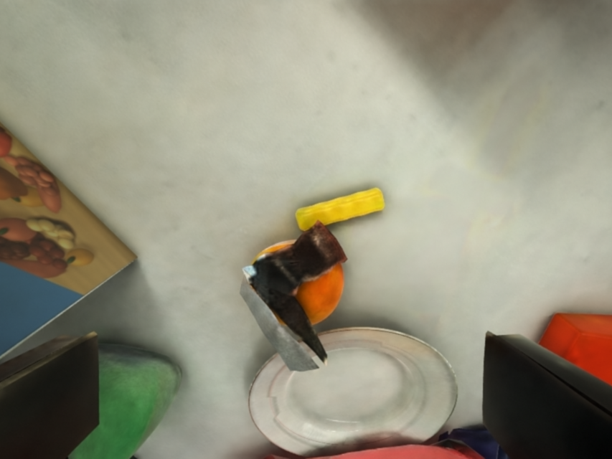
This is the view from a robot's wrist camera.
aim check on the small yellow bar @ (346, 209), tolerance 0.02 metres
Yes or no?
no

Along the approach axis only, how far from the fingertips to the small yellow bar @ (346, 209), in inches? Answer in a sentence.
The along-axis distance from the fingertips to the small yellow bar @ (346, 209) works out to 3.4 inches.

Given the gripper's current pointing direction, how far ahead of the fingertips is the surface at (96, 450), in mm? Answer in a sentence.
In the pointing direction, the distance still to close between the jaws and the surface at (96, 450) is 74 millimetres.

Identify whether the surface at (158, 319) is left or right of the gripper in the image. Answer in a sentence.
To center on the surface at (158, 319), the arm must translate left.

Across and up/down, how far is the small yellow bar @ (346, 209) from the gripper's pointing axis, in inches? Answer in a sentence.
To line the gripper up with the small yellow bar @ (346, 209) in its own frame, it should move 1.1 inches right and 1.5 inches up.

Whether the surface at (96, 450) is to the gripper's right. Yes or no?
no

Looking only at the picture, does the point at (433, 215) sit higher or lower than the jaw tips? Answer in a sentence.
In the picture, the point at (433, 215) appears higher than the jaw tips.

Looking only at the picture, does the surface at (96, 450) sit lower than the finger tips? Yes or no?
Yes.

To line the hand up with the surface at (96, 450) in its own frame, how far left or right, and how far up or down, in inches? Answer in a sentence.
To center the surface at (96, 450) on the tool axis, the gripper moves 4.7 inches left and 4.0 inches down.

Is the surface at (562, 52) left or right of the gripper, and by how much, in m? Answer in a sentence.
Measured sideways from the fingers, the position of the surface at (562, 52) is 0.137 metres right.

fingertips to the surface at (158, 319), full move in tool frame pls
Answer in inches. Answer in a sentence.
In gripper coordinates, the offset from the fingertips to the surface at (158, 319) is 4.3 inches left, 1.7 inches down and 4.9 inches forward.

